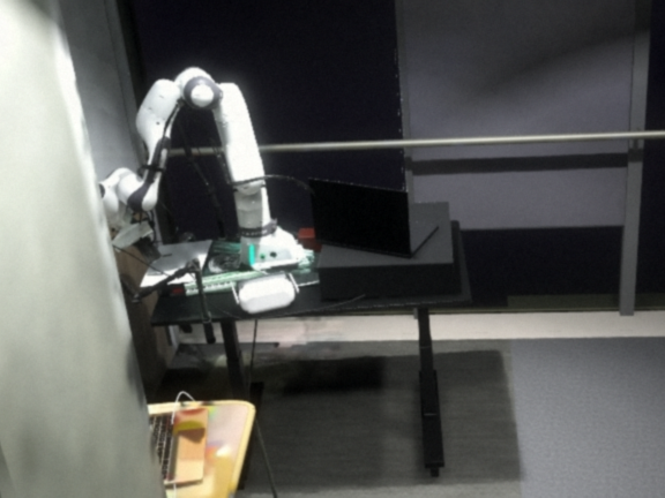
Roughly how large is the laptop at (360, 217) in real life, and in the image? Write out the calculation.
True span ≈ 43.4 cm
Edge pixels: (311, 209), (437, 230)
Span in the image = √((437 − 311)² + (230 − 209)²) = 128 px
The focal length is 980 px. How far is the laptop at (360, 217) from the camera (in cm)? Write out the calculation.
Distance = focal length × true span / span in the image = 980 × 43.4 / 128 = 332.3 cm
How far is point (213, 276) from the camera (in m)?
3.367
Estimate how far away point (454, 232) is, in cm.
362.1
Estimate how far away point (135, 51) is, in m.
4.063
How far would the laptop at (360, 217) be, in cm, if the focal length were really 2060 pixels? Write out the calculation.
Distance = focal length × true span / span in the image = 2060 × 43.4 / 128 = 698.5 cm
